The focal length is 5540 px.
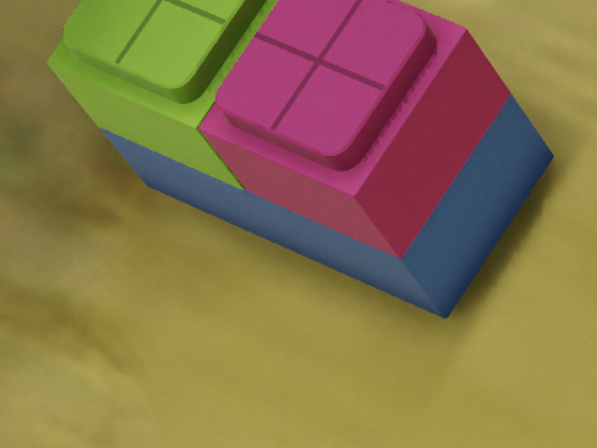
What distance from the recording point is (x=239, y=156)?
84.8 cm

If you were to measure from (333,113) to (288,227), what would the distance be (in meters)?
0.039

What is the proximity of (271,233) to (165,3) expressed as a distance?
0.044 m

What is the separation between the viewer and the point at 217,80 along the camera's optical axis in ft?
2.793

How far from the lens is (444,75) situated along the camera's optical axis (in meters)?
0.837

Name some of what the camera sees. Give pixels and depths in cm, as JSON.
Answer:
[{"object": "long blue brick", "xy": [467, 213], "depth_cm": 85.4}, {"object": "pink square brick", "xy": [301, 106], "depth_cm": 83.6}]

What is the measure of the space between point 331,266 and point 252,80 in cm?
4.3

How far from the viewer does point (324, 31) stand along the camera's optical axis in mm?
841

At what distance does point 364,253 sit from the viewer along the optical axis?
85.4cm

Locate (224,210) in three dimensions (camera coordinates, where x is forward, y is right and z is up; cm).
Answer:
(88.1, -1.2, 0.2)

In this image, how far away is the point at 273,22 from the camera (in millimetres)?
846

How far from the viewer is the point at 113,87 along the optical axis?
0.859 m

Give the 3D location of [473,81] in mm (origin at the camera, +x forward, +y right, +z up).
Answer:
(844, 27, 22)

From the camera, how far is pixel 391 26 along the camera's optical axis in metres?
0.837

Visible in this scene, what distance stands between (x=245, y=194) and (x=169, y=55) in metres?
0.028
